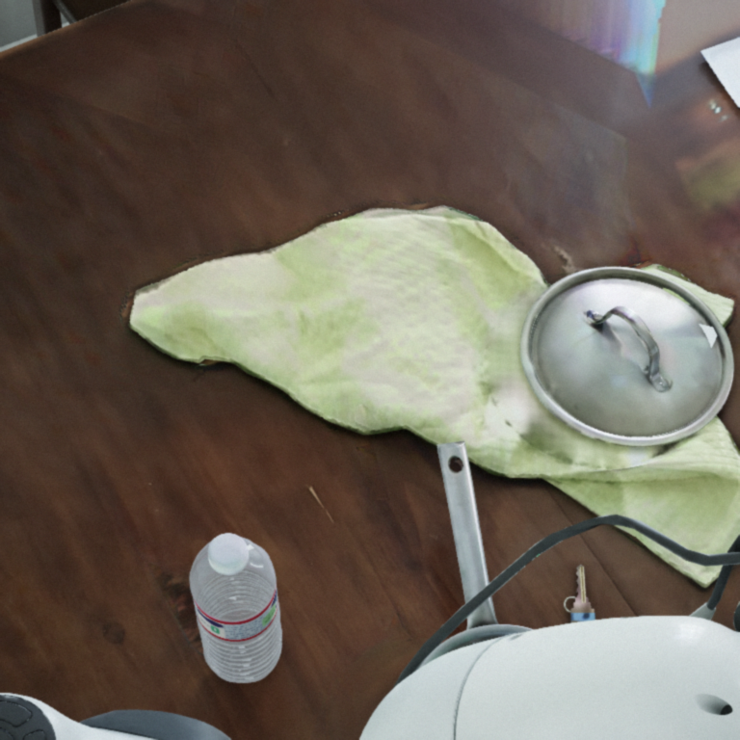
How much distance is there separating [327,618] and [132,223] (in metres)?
0.447

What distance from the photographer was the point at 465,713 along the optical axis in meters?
0.654

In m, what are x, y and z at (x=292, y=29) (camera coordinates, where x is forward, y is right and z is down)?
(1.692, -0.080, -0.354)

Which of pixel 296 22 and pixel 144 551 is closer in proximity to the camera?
pixel 144 551

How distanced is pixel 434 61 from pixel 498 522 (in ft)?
1.724

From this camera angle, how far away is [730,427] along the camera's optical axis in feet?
4.763

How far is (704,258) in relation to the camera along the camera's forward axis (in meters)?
1.547

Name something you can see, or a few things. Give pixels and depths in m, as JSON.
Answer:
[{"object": "clear water bottle", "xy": [250, 632], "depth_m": 1.228}, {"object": "yellow green towel", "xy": [436, 346], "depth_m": 1.473}, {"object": "steel pot lid", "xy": [635, 373], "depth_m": 1.459}]

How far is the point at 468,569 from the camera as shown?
1284 millimetres

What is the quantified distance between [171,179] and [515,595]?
0.538m

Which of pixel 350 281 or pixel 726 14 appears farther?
pixel 726 14

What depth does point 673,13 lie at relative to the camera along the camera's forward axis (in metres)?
1.710

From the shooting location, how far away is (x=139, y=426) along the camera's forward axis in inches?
56.90

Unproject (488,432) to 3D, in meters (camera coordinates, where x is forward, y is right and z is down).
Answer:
(1.434, 0.104, 0.055)

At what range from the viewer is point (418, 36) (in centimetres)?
168.9

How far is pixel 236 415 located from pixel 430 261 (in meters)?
0.234

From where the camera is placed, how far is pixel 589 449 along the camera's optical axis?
4.671 feet

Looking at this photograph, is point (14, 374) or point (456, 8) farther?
point (456, 8)
